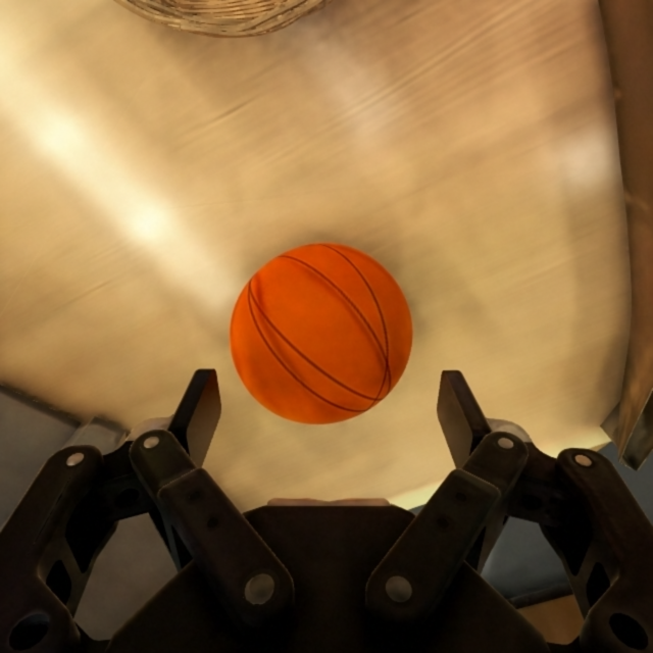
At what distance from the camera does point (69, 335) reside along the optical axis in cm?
25.8

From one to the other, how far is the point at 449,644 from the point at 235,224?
7.92 inches

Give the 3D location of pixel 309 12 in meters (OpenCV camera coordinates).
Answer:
(-0.006, -0.104, 0.141)

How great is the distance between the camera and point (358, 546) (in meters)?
0.093

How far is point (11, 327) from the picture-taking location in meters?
0.255

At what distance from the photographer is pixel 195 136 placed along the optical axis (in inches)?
8.16

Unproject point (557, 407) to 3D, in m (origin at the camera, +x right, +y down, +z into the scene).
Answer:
(0.156, 0.055, 0.285)

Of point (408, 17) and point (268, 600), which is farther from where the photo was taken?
point (408, 17)

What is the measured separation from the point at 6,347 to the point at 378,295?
0.236m

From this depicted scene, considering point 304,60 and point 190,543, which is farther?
point 304,60

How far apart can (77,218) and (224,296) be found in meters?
0.086

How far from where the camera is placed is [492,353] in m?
0.265

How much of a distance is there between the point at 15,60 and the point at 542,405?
34.7cm

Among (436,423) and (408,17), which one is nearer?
(408,17)

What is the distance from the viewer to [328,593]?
83 mm

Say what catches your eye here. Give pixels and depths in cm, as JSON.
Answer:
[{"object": "orange toy basketball", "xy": [303, 324], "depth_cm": 16.9}]

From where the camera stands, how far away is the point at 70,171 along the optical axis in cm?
21.5

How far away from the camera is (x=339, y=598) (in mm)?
82
